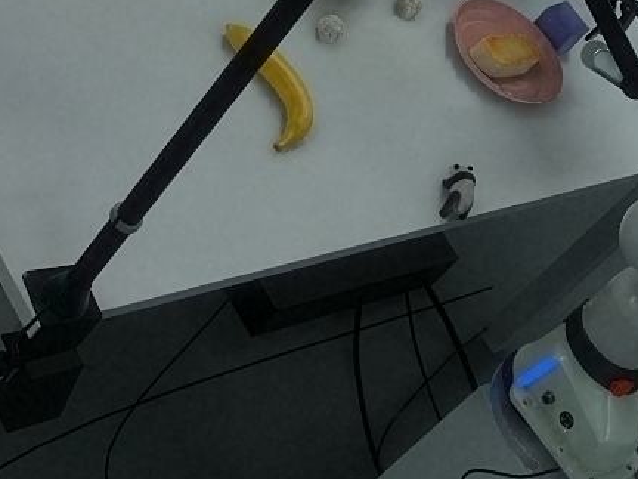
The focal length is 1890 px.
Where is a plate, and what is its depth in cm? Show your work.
Pixel: (477, 12)
Edges: (460, 4), (553, 98)
Apparent size = sqrt((553 - 460)**2 + (98 - 4)**2) = 132 px
True size ~ 19.6 cm
Distance = focal length * true size / apparent size = 1890 * 19.6 / 132 = 280.6 cm
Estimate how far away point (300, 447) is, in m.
3.151
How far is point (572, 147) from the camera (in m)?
2.793
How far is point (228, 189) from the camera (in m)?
2.314
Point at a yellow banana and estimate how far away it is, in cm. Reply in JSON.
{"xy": [297, 117], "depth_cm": 243.5}
